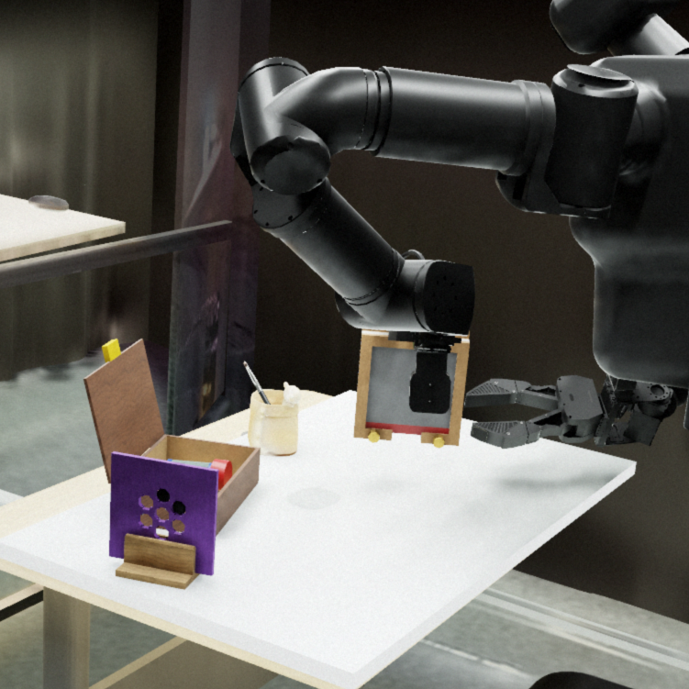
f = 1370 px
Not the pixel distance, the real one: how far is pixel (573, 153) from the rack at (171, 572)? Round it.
Around 2 feet.
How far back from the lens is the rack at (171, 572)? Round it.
Around 5 feet.
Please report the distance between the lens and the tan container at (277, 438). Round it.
Around 6 feet.
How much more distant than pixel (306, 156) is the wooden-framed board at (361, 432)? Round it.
Around 2 feet.
